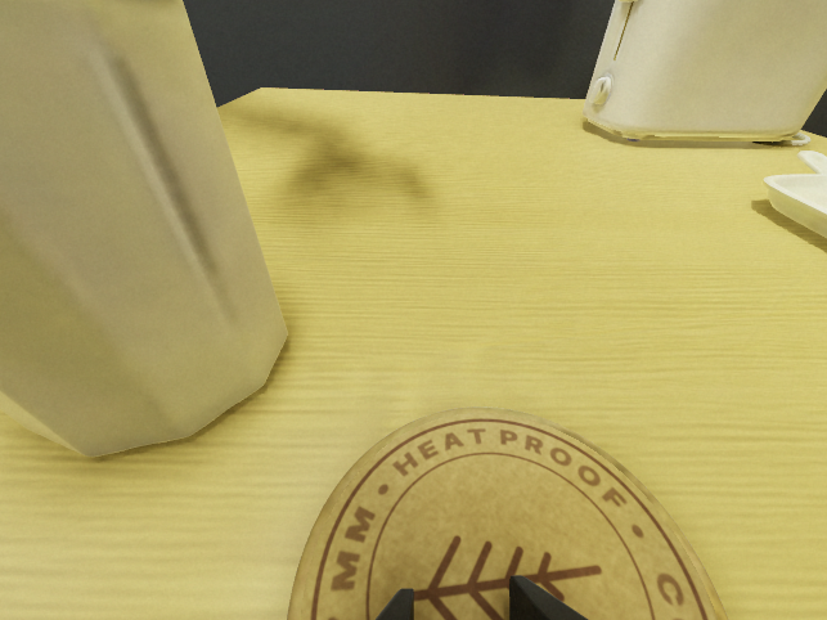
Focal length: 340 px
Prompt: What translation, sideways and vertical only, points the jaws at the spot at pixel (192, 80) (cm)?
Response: Left 6.1 cm, up 11.5 cm.

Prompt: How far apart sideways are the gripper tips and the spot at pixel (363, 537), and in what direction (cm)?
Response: Left 2.3 cm.

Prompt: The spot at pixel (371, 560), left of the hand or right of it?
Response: Left.

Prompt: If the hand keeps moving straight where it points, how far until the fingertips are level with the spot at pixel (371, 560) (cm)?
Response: 1.2 cm.

